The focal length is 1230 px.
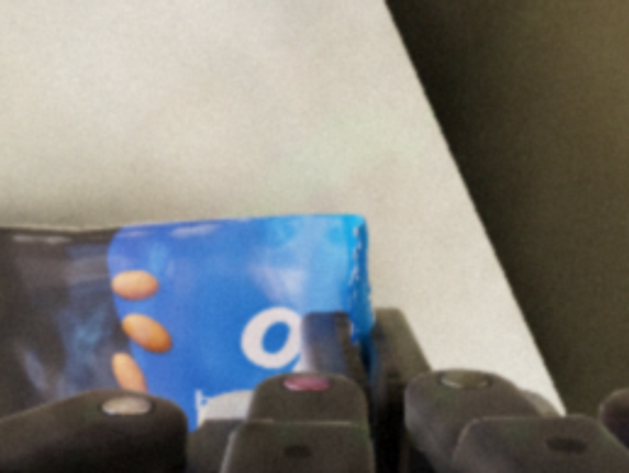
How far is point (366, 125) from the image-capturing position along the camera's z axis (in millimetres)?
210

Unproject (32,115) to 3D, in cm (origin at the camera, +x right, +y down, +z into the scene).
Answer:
(-4.8, -2.0, 20.5)

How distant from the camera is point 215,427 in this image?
13.2cm

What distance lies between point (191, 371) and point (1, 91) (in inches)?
2.33

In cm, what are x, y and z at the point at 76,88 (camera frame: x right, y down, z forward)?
(-4.0, -2.5, 20.4)

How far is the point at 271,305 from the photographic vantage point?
181 mm

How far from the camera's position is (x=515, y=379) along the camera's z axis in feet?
0.715

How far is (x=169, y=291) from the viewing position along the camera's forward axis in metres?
0.185

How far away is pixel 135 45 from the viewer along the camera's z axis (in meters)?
0.204

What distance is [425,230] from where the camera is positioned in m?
0.214

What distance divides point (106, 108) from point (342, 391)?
3.80 inches

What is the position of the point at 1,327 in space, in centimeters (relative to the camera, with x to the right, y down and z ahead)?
(-5.1, 1.5, 19.9)

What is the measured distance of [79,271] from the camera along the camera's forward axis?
0.193m

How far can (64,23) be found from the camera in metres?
0.202
